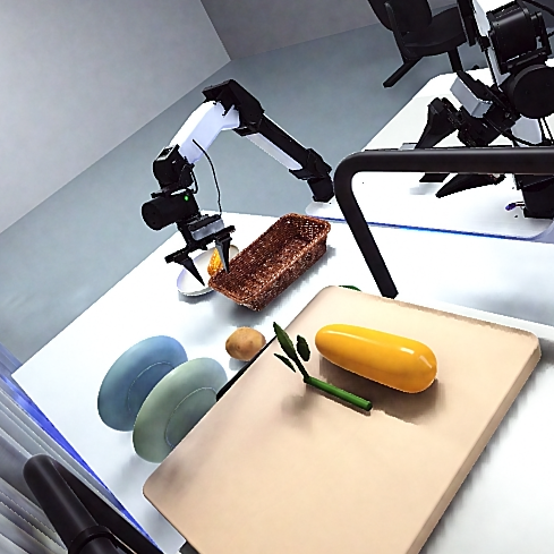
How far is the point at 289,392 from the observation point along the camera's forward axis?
480mm

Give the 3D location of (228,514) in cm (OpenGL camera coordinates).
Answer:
(-3.7, -17.9, -40.8)

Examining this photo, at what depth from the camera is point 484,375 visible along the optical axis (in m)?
0.403

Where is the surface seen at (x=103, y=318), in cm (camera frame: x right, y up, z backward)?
(-48.9, -11.8, -153.3)

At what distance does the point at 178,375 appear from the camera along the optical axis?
829 millimetres

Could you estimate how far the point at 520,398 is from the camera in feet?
1.295

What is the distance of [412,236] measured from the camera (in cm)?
116.7

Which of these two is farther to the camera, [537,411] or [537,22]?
[537,22]

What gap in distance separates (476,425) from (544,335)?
106 millimetres

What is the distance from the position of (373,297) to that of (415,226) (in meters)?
0.742

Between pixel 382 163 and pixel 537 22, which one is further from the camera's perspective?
pixel 537 22

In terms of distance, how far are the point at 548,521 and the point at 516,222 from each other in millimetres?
847

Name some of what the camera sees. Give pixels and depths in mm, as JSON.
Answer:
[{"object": "black shelf", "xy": [69, 517], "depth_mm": 306}, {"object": "green leafy sprig", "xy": [286, 348], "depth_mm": 463}, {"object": "brown woven basket", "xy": [261, 273], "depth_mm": 1301}, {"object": "yellow elongated toy", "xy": [381, 349], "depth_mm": 413}]

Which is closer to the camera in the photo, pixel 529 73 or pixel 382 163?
pixel 382 163

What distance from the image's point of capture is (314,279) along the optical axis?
1.211 m

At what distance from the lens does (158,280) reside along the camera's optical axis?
1.563 m

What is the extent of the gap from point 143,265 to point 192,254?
0.639ft

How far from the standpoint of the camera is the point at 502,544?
325 mm
